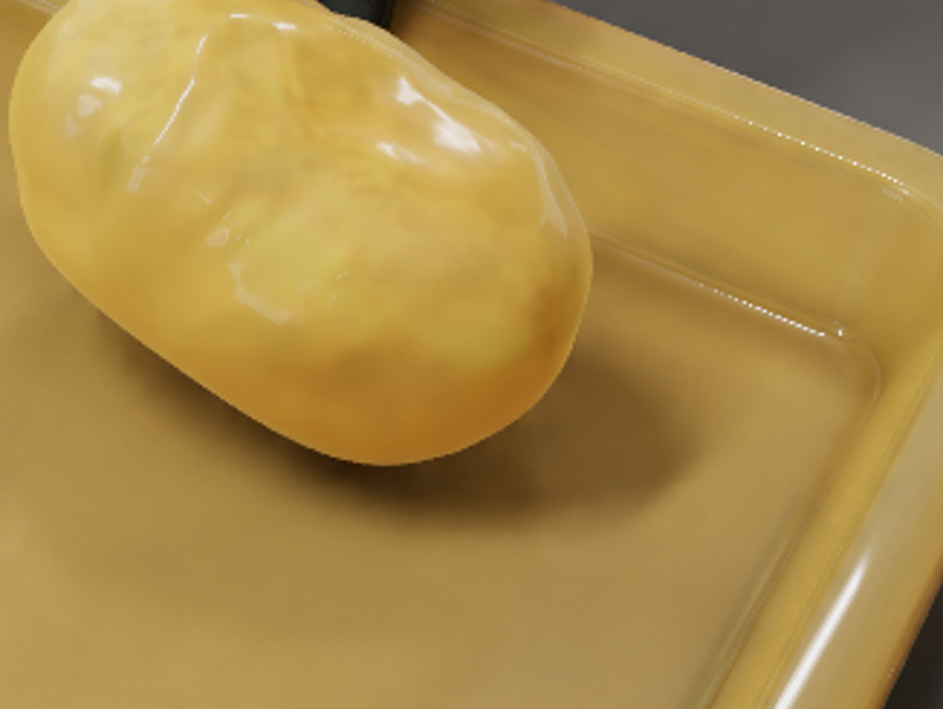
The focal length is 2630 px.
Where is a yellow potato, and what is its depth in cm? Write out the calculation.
Pixel: (224, 218)
Edges: (40, 33), (550, 384)
Size in pixels = √((550 − 40)² + (384 − 33)²) = 619 px
True size ≈ 9.1 cm
Distance = focal length × true size / size in pixels = 2630 × 9.1 / 619 = 38.7 cm
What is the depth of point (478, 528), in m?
0.405
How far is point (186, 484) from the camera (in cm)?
40.5
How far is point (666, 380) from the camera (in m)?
0.435
